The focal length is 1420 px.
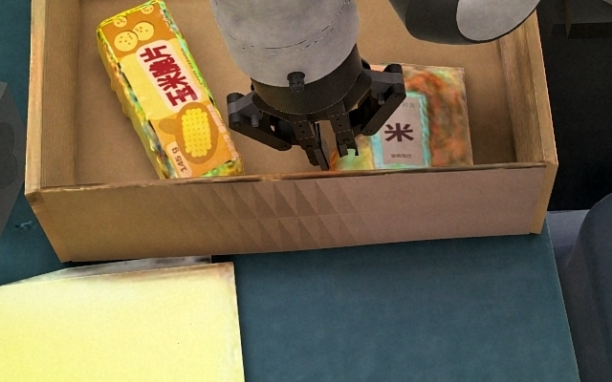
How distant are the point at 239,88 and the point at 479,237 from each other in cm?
22.7

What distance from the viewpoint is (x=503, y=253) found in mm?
1067

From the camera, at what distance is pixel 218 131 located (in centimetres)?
106.0

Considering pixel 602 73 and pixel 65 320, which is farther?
pixel 602 73

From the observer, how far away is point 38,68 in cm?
101.8

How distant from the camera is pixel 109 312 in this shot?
3.414ft

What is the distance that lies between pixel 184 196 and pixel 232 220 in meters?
0.050

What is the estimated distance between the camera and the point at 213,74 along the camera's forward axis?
1.141 metres

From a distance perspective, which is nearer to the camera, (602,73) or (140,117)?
(140,117)

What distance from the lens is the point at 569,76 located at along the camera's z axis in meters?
1.238

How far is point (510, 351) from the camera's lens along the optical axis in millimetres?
1030

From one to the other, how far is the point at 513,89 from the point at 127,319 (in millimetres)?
343

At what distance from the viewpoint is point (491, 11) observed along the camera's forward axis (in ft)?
2.553

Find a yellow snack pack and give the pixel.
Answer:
(175,107)

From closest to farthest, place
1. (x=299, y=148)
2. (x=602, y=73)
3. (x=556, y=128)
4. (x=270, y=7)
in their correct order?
(x=270, y=7), (x=299, y=148), (x=602, y=73), (x=556, y=128)

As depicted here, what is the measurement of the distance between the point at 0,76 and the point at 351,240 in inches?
12.66

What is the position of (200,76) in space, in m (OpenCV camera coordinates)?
(-0.081, -0.088, 1.086)

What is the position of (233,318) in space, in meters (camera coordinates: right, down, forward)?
(-0.053, 0.093, 1.037)
